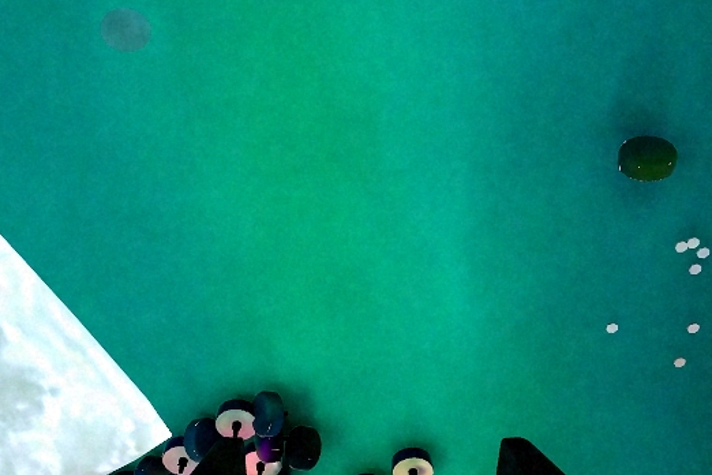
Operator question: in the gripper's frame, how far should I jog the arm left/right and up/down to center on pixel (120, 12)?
left 3.7 centimetres, then up 5.0 centimetres
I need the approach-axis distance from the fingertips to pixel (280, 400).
about 4.0 centimetres
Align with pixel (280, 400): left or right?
left
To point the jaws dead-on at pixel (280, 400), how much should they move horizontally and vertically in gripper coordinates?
left 1.5 centimetres, then down 2.2 centimetres
